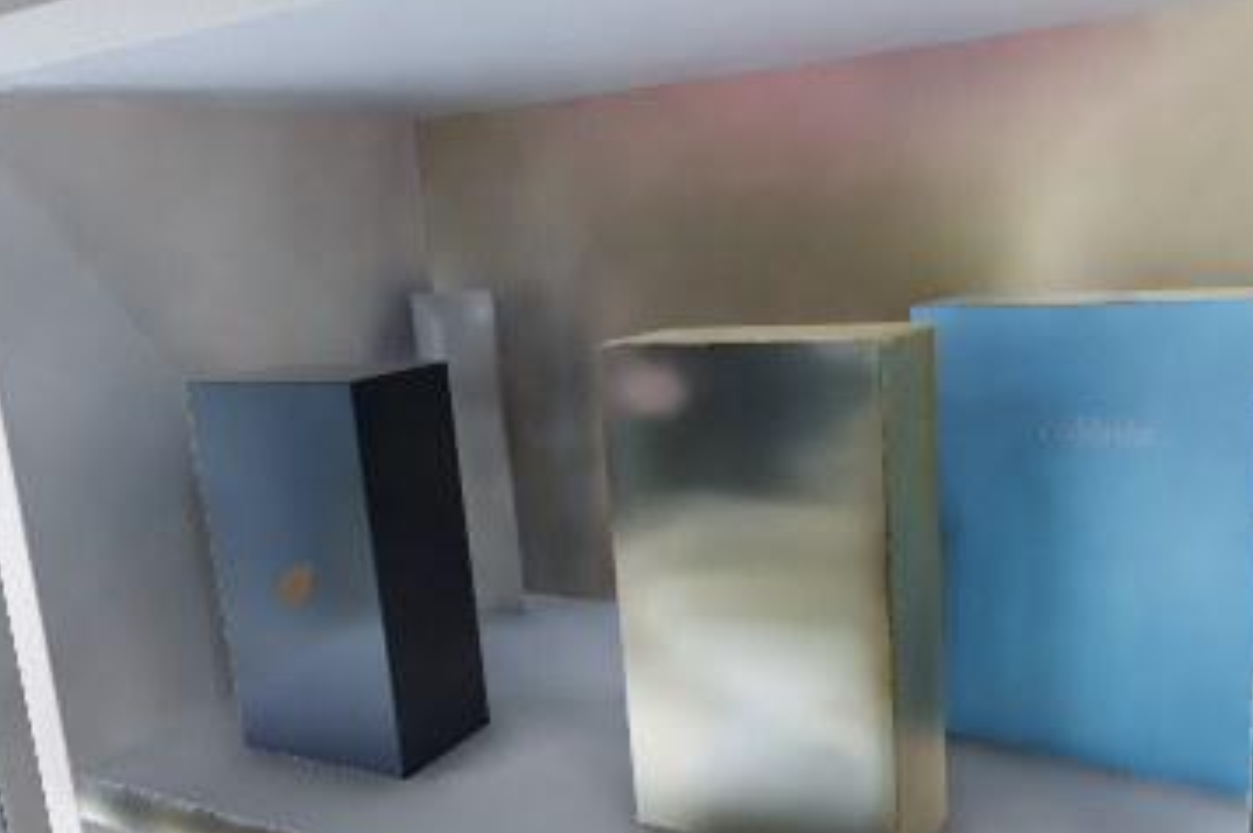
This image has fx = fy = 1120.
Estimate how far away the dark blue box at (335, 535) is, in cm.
35.3
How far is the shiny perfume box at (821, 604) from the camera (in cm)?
29.3
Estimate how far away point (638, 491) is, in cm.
29.0
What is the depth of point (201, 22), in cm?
27.2
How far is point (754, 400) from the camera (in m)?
0.267
